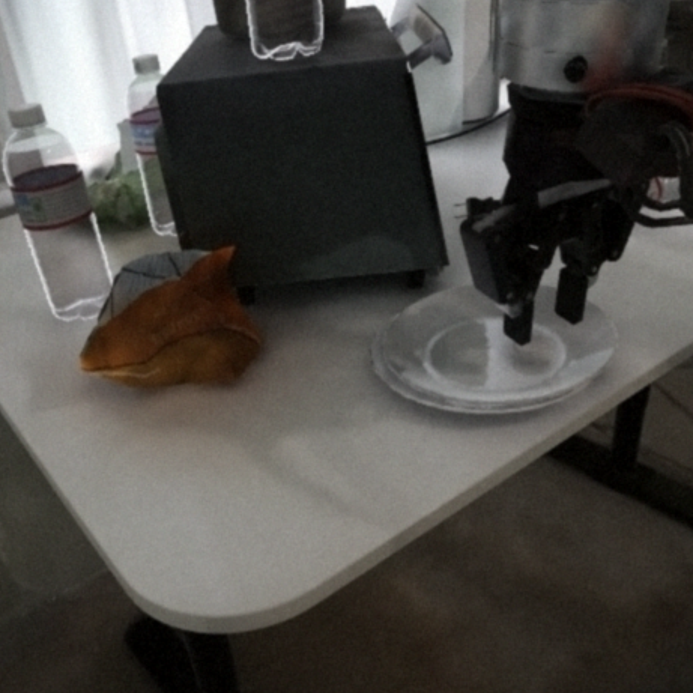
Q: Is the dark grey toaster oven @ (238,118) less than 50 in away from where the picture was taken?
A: yep
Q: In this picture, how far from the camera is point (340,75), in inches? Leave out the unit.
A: 23.4
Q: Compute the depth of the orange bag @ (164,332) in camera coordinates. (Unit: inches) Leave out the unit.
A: 23.1
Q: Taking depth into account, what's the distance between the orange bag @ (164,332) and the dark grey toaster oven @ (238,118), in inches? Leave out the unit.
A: 7.2
